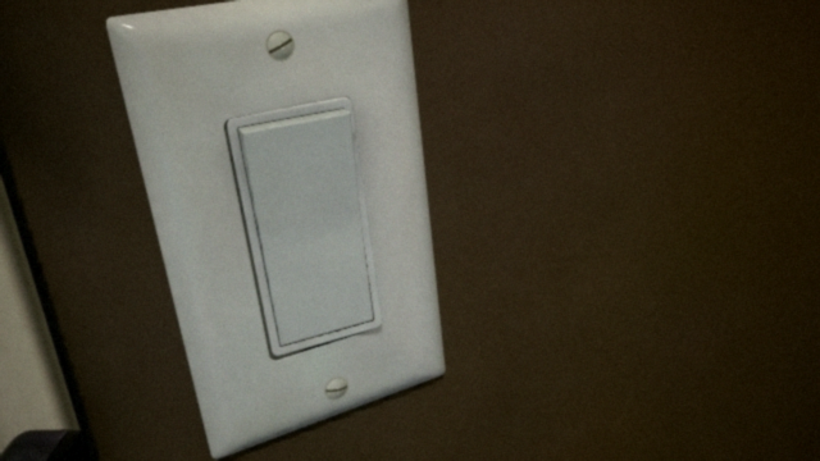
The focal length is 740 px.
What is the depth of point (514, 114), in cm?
22.2
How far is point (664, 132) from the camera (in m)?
0.252
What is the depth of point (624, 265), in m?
0.261
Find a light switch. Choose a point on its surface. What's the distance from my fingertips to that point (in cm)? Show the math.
Where the fingertips would meet: pixel (464, 422), depth ≈ 9.9 cm
Light switch: pixel (281, 169), depth ≈ 18.2 cm
Ahead = object depth − fingertip depth = 18.2 − 9.9 = 8.3 cm
Right of the fingertips ≈ -3.9 cm
Down from the fingertips ≈ -4.1 cm
Distance = √(ahead² + right² + down²) = √(8.3² + (-3.9)² + (-4.1)²) = 10.0 cm
